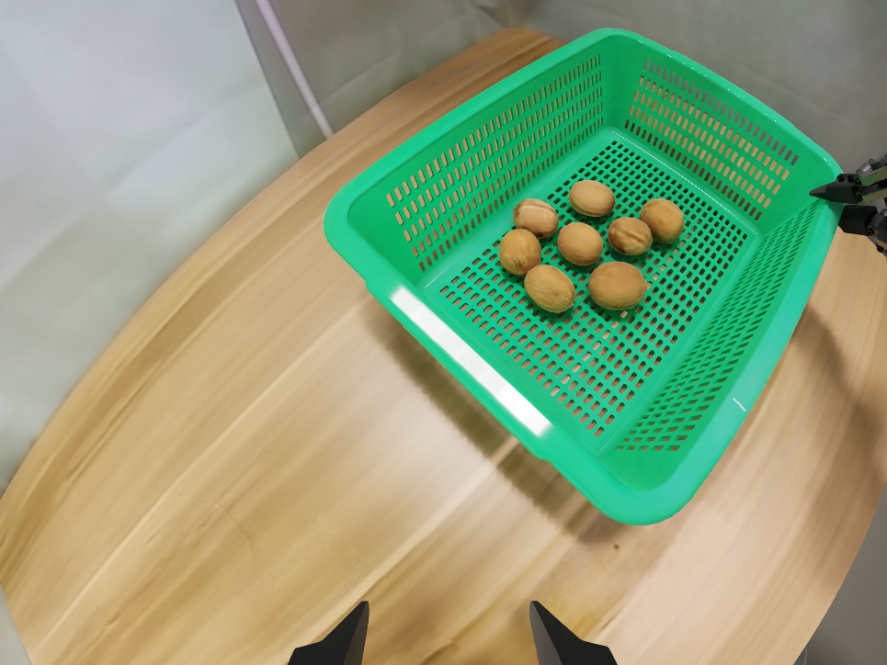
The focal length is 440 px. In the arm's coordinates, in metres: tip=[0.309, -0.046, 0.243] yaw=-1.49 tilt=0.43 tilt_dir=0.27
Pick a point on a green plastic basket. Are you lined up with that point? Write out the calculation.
Green plastic basket: at (775, 289)
Where the gripper would land: (465, 551)
Offset right in the image: about 0.200 m
Offset up in the image: about 0.140 m
Image right, in the arm's axes = (cos(yaw), sin(yaw)) = (cos(-1.49), sin(-1.49)) = (0.081, -0.997)
Image up, in the arm's axes = (-sin(yaw), cos(yaw)) = (0.997, 0.081)
Move = offset right * image right + offset up * image up = 0.200 * (0.081, -0.997) + 0.140 * (0.997, 0.081) = (0.156, -0.188) m
New position = tip + move = (0.309, -0.046) + (0.156, -0.188) = (0.465, -0.234) m
Distance to move = sqrt(0.156^2 + (-0.188)^2) = 0.244 m
Lined up (within 0.02 m)? 0.244 >= 0.02, so no
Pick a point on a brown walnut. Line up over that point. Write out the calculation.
Brown walnut: at (546, 287)
Where the gripper would land: (465, 551)
Offset right in the image: about 0.059 m
Offset up in the image: about 0.174 m
Image right, in the arm's axes = (cos(yaw), sin(yaw)) = (cos(-1.49), sin(-1.49)) = (0.081, -0.997)
Image up, in the arm's axes = (-sin(yaw), cos(yaw)) = (0.997, 0.081)
Move = offset right * image right + offset up * image up = 0.059 * (0.081, -0.997) + 0.174 * (0.997, 0.081) = (0.178, -0.045) m
New position = tip + move = (0.309, -0.046) + (0.178, -0.045) = (0.487, -0.091) m
Distance to move = sqrt(0.178^2 + (-0.045)^2) = 0.184 m
Lined up already (within 0.02 m)? 0.184 >= 0.02, so no
